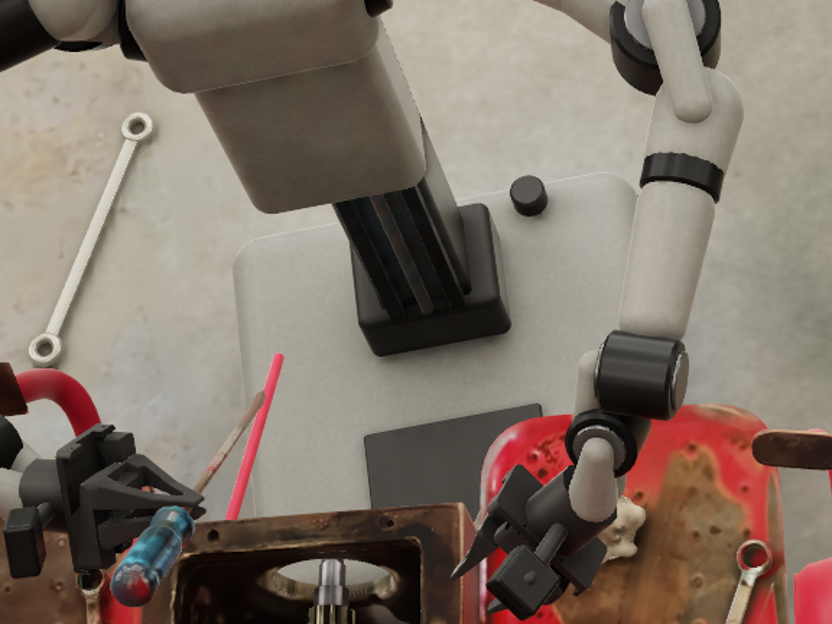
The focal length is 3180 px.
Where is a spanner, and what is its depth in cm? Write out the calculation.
Position in the image: (130, 146)
Endpoints: (38, 365), (144, 112)
Span in the image = √((144 - 38)² + (365 - 112)²) = 274 px
Physical span ≈ 35.3 cm
Distance = focal length × physical span / span in the image = 3180 × 35.3 / 274 = 409.7 cm
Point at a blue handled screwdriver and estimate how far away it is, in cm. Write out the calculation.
Position in the image: (156, 562)
Endpoints: (135, 541), (173, 567)
Span in the image = √((173 - 135)² + (567 - 541)²) = 46 px
Physical span ≈ 3.3 cm
Distance = focal length × physical span / span in the image = 3180 × 3.3 / 46 = 228.1 cm
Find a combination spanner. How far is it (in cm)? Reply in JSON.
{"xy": [741, 603], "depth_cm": 265.2}
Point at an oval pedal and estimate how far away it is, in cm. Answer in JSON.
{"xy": [777, 452], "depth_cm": 262.2}
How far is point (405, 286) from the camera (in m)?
3.43
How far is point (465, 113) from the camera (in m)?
3.88
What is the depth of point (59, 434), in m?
3.78
